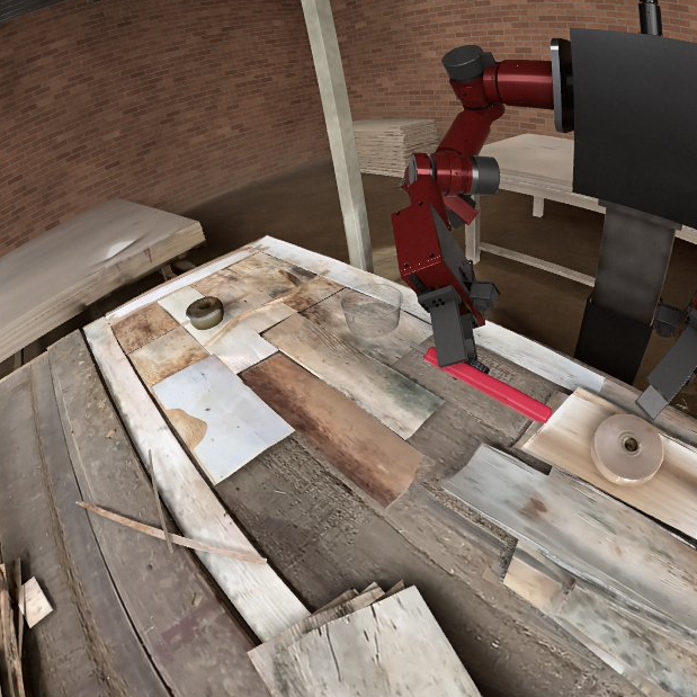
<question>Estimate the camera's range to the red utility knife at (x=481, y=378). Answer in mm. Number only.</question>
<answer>354</answer>
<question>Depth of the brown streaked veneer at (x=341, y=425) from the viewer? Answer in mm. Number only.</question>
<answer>612</answer>
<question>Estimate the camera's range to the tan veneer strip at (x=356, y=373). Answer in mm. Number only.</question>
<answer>707</answer>
